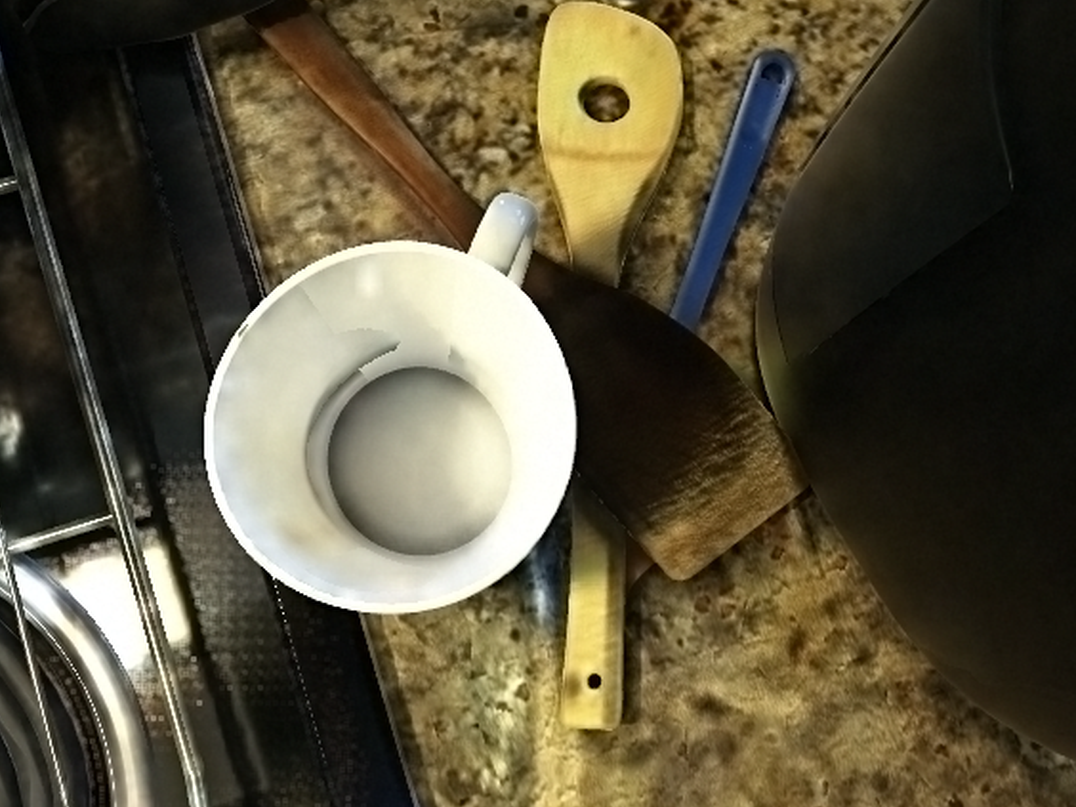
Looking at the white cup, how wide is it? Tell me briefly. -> Best guess: 8.8 cm.
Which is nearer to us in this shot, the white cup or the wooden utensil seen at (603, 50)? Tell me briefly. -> The white cup.
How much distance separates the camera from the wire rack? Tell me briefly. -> 31.6 cm or so.
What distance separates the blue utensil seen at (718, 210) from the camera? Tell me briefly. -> 37.3 cm.
